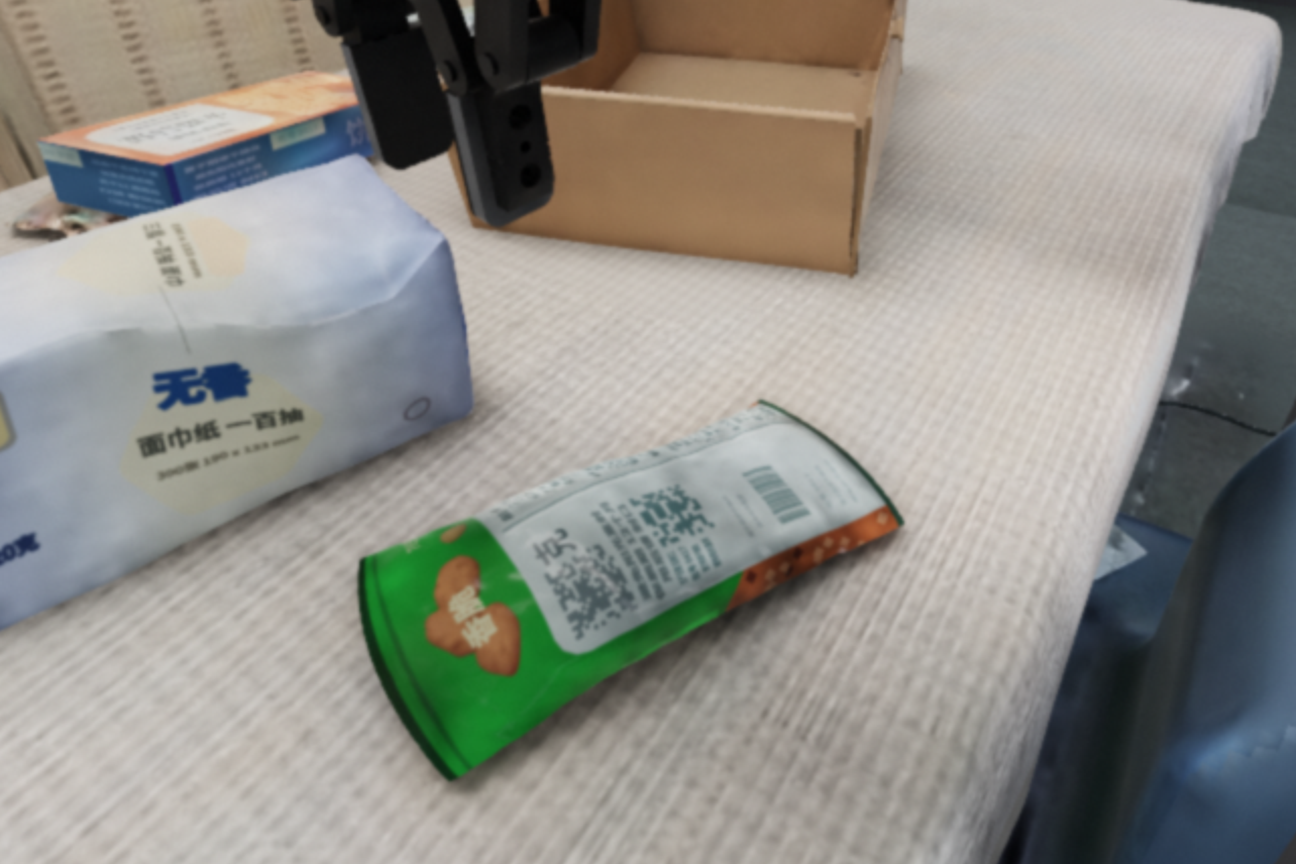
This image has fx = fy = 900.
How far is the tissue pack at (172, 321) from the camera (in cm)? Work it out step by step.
Actual span ≈ 13.5 cm
Endpoints: (127, 220), (255, 508)
Apparent span = √((255 − 127)² + (508 − 220)²) = 315 px
Distance from the camera = focal length × actual span ÷ apparent span = 900 × 13.5 ÷ 315 = 38.6 cm
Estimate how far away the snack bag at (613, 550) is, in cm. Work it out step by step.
Actual span ≈ 19.3 cm
Endpoints: (381, 683), (821, 433)
Apparent span = √((821 − 381)² + (683 − 433)²) = 506 px
Distance from the camera = focal length × actual span ÷ apparent span = 900 × 19.3 ÷ 506 = 34.3 cm
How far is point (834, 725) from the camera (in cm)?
31.2
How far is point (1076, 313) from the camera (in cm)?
51.8
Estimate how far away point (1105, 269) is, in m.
0.557
